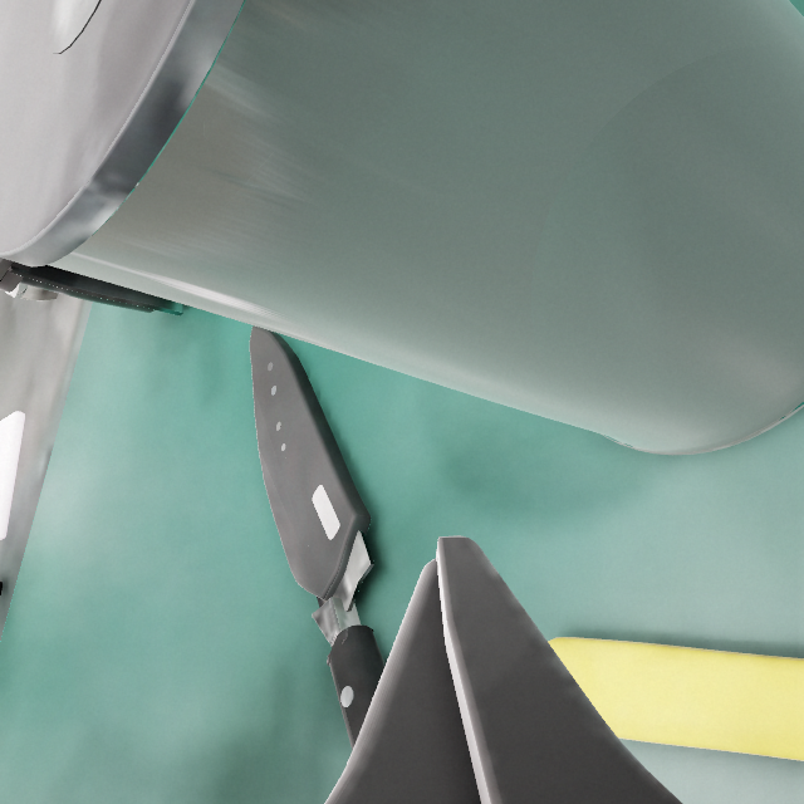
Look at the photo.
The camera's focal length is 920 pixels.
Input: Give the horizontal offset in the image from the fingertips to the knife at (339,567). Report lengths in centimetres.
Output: left: 2.8 centimetres
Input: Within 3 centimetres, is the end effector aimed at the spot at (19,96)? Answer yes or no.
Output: no
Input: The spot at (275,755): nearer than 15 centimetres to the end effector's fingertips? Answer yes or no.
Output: no
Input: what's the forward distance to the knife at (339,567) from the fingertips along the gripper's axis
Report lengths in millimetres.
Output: 204 millimetres
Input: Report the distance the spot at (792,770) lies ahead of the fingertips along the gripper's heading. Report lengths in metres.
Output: 0.077 metres
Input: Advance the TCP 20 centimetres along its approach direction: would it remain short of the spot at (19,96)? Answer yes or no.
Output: no
